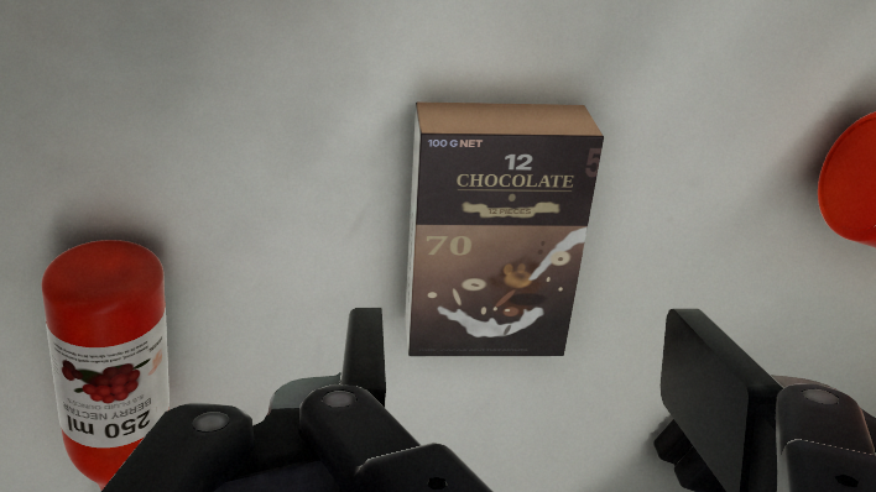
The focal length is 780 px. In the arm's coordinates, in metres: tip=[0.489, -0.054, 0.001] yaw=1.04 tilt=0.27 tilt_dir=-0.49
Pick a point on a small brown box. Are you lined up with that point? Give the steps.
Small brown box: at (501, 216)
Going straight down, the gripper lands at: (489, 223)
Offset right in the image: about 0.003 m
Offset up in the image: about 0.002 m
Image right, in the arm's axes = (cos(yaw), sin(yaw)) = (cos(1.04), sin(1.04)) = (0.506, 0.862)
Image up, in the arm's axes = (-sin(yaw), cos(yaw)) = (-0.862, 0.506)
Move = offset right * image right + offset up * image up = 0.003 * (0.506, 0.862) + 0.002 * (-0.862, 0.506) = (0.000, 0.004) m
Goal = tip + move = (0.489, -0.054) + (0.000, 0.004) = (0.489, -0.050) m
Distance to move = sqrt(0.000^2 + 0.004^2) = 0.004 m
Lined up (within 0.02 m)? 0.004 < 0.02, so yes
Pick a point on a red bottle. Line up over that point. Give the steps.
Red bottle: at (111, 377)
Going straight down, the gripper lands at: (489, 223)
Offset right in the image: about -0.102 m
Offset up in the image: about -0.044 m
Image right, in the arm's axes = (cos(yaw), sin(yaw)) = (cos(1.04), sin(1.04)) = (0.506, 0.862)
Image up, in the arm's axes = (-sin(yaw), cos(yaw)) = (-0.862, 0.506)
Move = offset right * image right + offset up * image up = -0.102 * (0.506, 0.862) + (-0.044) * (-0.862, 0.506) = (-0.014, -0.110) m
Goal = tip + move = (0.489, -0.054) + (-0.014, -0.110) = (0.475, -0.164) m
Distance to move = sqrt((-0.014)^2 + (-0.110)^2) = 0.111 m
Already lined up (within 0.02 m)? 0.111 >= 0.02, so no
